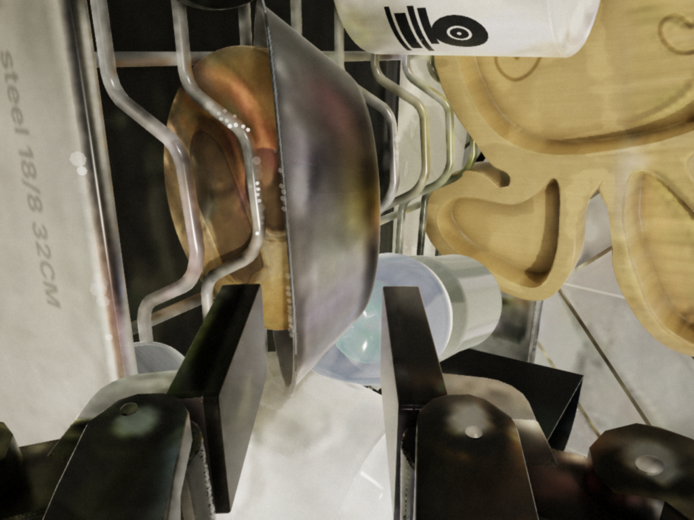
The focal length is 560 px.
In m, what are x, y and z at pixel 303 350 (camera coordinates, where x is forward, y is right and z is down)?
(0.159, -0.012, 0.025)

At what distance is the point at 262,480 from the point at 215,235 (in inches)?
3.69

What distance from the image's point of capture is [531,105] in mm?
314

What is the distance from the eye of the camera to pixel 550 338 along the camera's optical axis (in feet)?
1.698

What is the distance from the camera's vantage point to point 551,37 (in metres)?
0.214

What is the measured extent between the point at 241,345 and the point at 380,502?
13.0 cm

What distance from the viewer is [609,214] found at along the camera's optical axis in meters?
0.297

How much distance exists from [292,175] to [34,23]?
0.061 m

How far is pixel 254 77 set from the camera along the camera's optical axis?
0.183m

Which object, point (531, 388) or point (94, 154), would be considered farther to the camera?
point (531, 388)

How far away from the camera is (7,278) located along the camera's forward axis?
129mm

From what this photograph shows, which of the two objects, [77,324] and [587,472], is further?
[77,324]

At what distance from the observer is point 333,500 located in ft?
0.641

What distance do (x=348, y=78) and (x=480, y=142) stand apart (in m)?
0.171

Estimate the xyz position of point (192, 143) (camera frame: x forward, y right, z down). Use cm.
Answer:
(21.4, -5.9, -4.4)

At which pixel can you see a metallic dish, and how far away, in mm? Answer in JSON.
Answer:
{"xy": [341, 233], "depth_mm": 153}

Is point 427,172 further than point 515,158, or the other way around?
point 515,158

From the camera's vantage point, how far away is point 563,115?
0.306 metres
